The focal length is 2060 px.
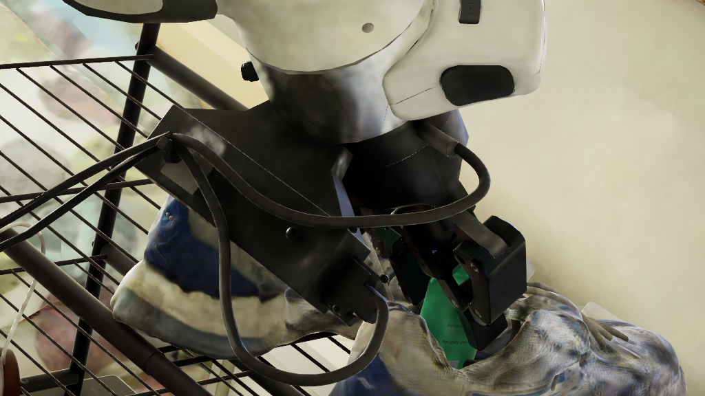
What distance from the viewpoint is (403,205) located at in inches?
37.55

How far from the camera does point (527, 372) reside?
1.065m

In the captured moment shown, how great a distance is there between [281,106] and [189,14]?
6.4 cm

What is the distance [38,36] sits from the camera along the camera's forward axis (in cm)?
278.8

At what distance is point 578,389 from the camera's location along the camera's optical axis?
110.6cm

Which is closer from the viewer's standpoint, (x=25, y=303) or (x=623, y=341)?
(x=623, y=341)

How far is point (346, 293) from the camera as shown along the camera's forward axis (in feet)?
2.850

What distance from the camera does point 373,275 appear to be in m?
0.867

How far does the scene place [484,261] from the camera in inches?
37.49

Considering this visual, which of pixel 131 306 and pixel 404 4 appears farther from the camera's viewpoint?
pixel 131 306

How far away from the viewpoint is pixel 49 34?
9.130 ft

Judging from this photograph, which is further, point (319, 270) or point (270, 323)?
point (270, 323)

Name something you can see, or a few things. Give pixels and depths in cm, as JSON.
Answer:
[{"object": "black metal shoe rack", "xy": [117, 335], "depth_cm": 116.4}]

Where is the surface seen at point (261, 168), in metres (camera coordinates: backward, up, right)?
(-0.910, 0.013, -0.040)

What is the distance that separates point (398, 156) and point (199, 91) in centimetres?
63.2

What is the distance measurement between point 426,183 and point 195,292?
0.787 ft

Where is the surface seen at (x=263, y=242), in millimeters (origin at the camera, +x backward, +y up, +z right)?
(-891, -19, -39)

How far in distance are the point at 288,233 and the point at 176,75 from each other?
69.6cm
